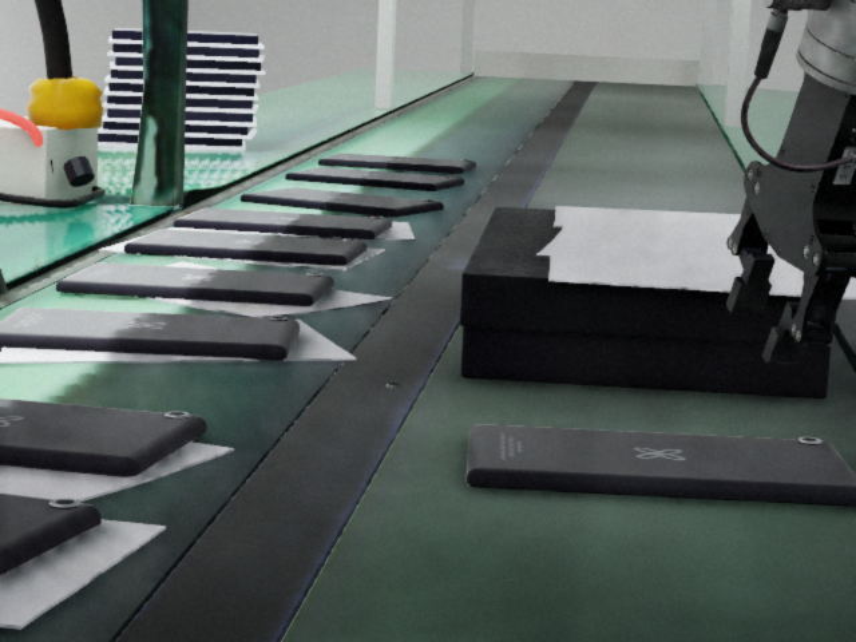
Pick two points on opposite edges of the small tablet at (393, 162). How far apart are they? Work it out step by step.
Actual span ≈ 21.9 cm
Edge pixels: (319, 159), (474, 167)
Span in the image = √((474 - 319)² + (167 - 159)²) = 155 px
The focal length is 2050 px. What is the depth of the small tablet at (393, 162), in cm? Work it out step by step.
Depth = focal length · actual span / span in the image = 2050 · 21.9 / 155 = 289.6 cm
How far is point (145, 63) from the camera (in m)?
2.186
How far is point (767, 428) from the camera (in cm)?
123.6
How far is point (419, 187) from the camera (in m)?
2.577
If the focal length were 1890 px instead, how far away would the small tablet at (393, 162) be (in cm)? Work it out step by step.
Depth = focal length · actual span / span in the image = 1890 · 21.9 / 155 = 267.0 cm
